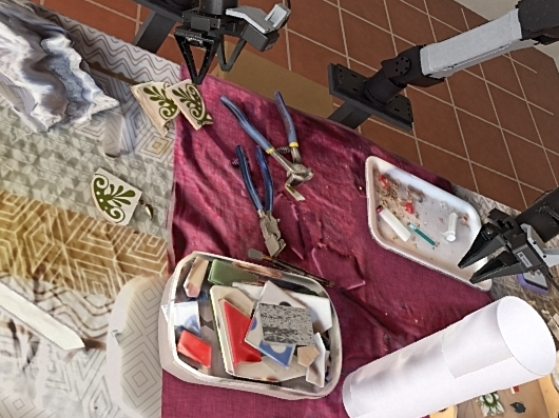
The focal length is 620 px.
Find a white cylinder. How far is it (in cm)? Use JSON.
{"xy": [522, 342], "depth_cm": 74.0}
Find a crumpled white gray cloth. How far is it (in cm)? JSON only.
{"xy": [40, 75], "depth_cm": 84.8}
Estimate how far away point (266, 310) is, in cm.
79.2
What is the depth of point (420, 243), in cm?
112.3
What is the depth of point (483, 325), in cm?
69.3
